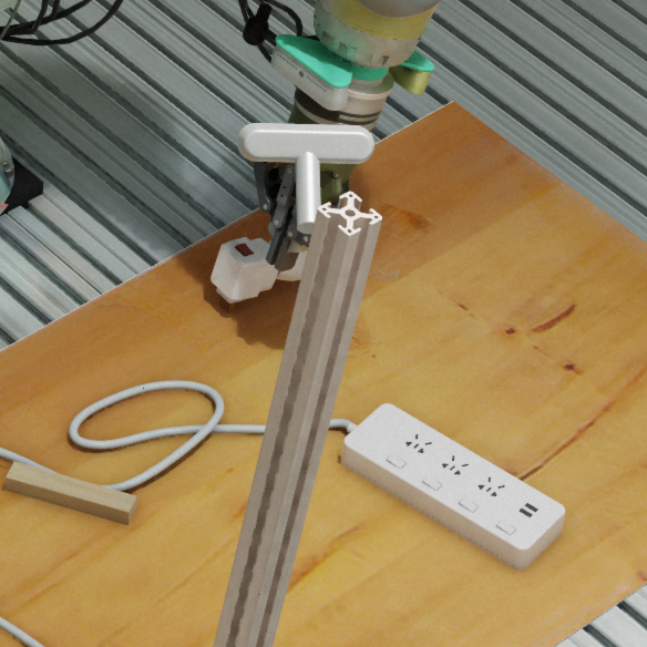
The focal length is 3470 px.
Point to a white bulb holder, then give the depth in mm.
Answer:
(249, 266), 3337 mm

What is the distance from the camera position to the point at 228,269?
334.7cm

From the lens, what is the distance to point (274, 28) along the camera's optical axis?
12.184ft

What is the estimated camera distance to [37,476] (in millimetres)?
3179

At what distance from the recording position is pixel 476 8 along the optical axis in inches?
148.52

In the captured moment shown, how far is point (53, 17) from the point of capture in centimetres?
336.7

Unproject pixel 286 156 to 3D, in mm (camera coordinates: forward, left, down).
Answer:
(2260, 24, -109)

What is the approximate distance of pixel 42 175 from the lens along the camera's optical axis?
3531mm

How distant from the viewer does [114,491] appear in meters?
3.174

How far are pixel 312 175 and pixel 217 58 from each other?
143.2 centimetres

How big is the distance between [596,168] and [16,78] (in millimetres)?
611

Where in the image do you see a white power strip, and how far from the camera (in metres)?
(400,440), 3.237 metres

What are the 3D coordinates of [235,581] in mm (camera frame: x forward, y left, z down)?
(2385, 61, 177)

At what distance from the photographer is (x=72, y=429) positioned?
3.235 metres
